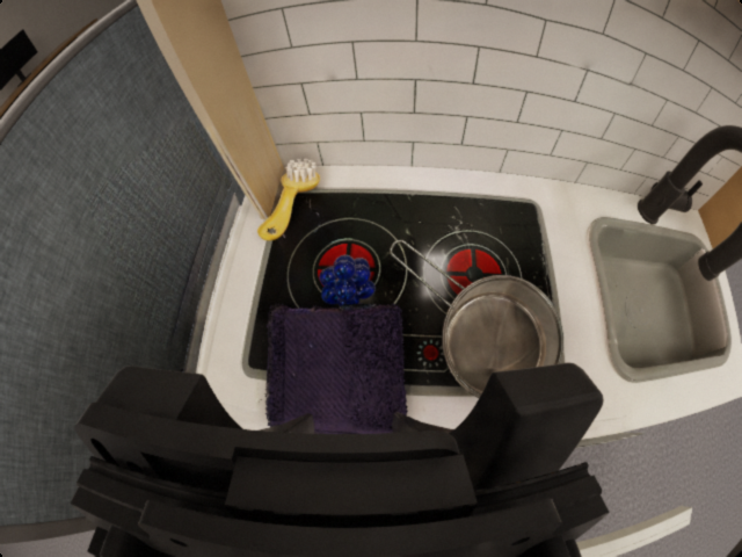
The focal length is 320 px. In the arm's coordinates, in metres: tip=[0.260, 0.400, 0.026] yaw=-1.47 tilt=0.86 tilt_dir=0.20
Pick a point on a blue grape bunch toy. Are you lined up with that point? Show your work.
Blue grape bunch toy: at (347, 287)
Spot straight below the gripper: (365, 416)
Offset right in the image ≈ -0.010 m
Offset up in the image ≈ 0.099 m
Image right, in the arm's axes = (cos(yaw), sin(yaw)) = (cos(-1.47), sin(-1.47)) = (0.101, -0.995)
Image up, in the arm's axes = (-sin(yaw), cos(yaw)) = (0.995, 0.101)
Move = offset right · image right + offset up · image up = -0.010 · (0.101, -0.995) + 0.099 · (0.995, 0.101) = (0.097, 0.020) m
Target = tip + move = (0.260, 0.400) + (0.097, 0.020) = (0.357, 0.420) m
Distance to move = √(0.097² + 0.020²) = 0.099 m
Lined up (within 0.02 m)? 0.099 ≥ 0.02, so no
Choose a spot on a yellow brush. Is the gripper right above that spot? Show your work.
Yellow brush: at (296, 183)
Spot straight below the gripper: (365, 416)
Offset right in the image ≈ -0.065 m
Offset up in the image ≈ 0.218 m
Image right, in the arm's axes = (cos(yaw), sin(yaw)) = (cos(-1.47), sin(-1.47)) = (0.101, -0.995)
Image up, in the arm's axes = (-sin(yaw), cos(yaw)) = (0.995, 0.101)
Move = offset right · image right + offset up · image up = -0.065 · (0.101, -0.995) + 0.218 · (0.995, 0.101) = (0.210, 0.087) m
Target = tip + move = (0.260, 0.400) + (0.210, 0.087) = (0.470, 0.487) m
Distance to move = √(0.210² + 0.087²) = 0.227 m
Lined up (within 0.02 m)? 0.227 ≥ 0.02, so no
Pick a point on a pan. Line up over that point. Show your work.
Pan: at (513, 322)
Spot straight below the gripper: (365, 416)
Offset right in the image ≈ 0.126 m
Offset up in the image ≈ 0.069 m
Image right, in the arm's axes = (cos(yaw), sin(yaw)) = (cos(-1.47), sin(-1.47)) = (0.101, -0.995)
Image up, in the arm's axes = (-sin(yaw), cos(yaw)) = (0.995, 0.101)
Move = offset right · image right + offset up · image up = 0.126 · (0.101, -0.995) + 0.069 · (0.995, 0.101) = (0.081, -0.118) m
Target = tip + move = (0.260, 0.400) + (0.081, -0.118) = (0.341, 0.282) m
Distance to move = √(0.081² + (-0.118)²) = 0.143 m
Lined up before the move (within 0.02 m)? 0.143 ≥ 0.02, so no
